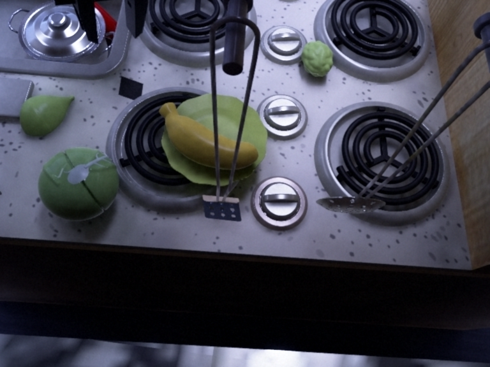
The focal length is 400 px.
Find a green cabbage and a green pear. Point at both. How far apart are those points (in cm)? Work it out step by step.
Green cabbage: at (81, 171), depth ≈ 33.3 cm
Green pear: at (46, 115), depth ≈ 39.0 cm
Offset in the image plane ≈ 8.0 cm
Depth offset = 39.0 − 33.3 = 5.7 cm
Distance = √(offset in the image plane² + depth offset²) = √(8.0² + 5.7²) = 9.8 cm
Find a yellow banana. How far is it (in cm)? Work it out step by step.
Position in the image: (191, 143)
Edge pixels: (178, 150), (198, 122)
Size in pixels = √((198 − 178)² + (150 − 122)²) = 34 px
True size ≈ 3.1 cm
Distance from the camera = focal length × true size / size in pixels = 400 × 3.1 / 34 = 36.5 cm
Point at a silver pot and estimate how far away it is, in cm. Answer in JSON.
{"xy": [99, 55], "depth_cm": 46.8}
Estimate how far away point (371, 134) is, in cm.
42.2
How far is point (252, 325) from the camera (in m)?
0.88
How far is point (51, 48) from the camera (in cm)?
45.6
